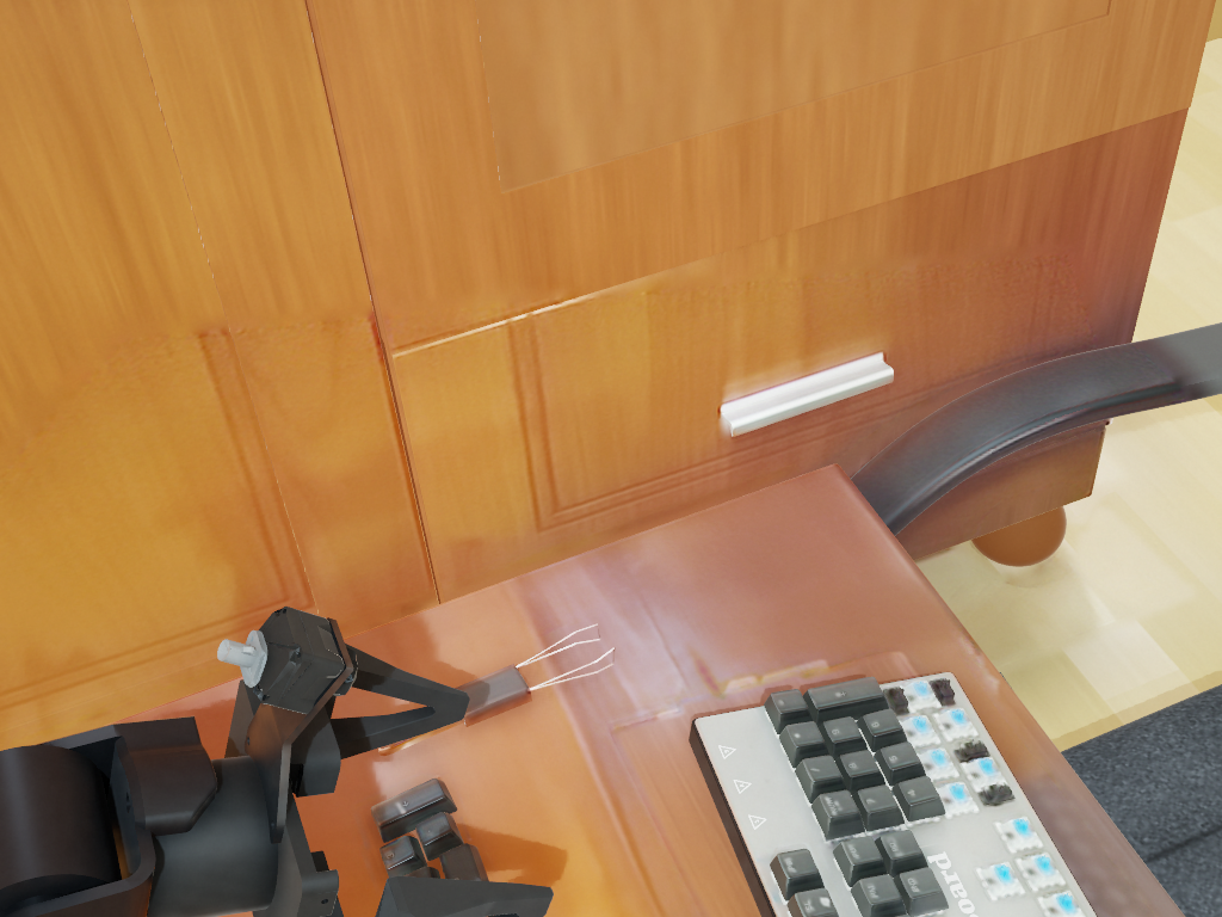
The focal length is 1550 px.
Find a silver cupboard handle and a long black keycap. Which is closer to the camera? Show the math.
Silver cupboard handle: pixel (765, 416), depth ~ 89.7 cm
Long black keycap: pixel (387, 822), depth ~ 71.9 cm
Comparison: 71.9 < 89.7
Closer: long black keycap
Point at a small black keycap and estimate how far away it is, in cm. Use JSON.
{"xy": [433, 837], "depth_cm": 71.1}
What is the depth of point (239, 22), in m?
0.636
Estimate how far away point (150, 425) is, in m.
0.759
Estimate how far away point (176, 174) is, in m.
0.673
